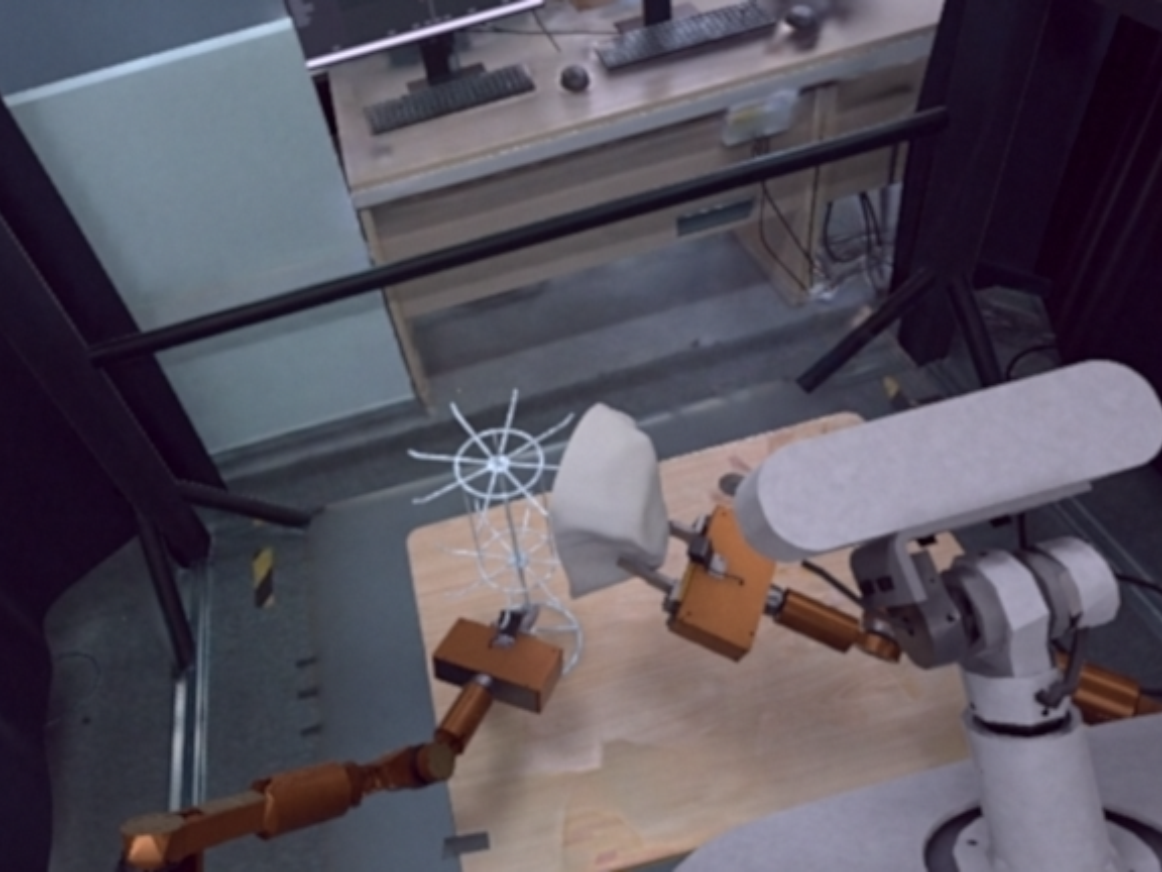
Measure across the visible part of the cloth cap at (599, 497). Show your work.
Physical size ≈ 13.2 cm
Edge pixels: (549, 511), (661, 482)
Apparent size = √((661 − 549)² + (511 − 482)²) = 116 px
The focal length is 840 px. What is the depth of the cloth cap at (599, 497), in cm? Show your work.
Distance from the camera = focal length × physical size / apparent size = 840 × 13.2 / 116 = 95.6 cm
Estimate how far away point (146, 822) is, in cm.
78.3
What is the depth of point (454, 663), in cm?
110.2
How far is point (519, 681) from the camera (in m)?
1.069
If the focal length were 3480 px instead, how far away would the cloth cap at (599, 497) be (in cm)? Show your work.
Distance from the camera = focal length × physical size / apparent size = 3480 × 13.2 / 116 = 396.0 cm
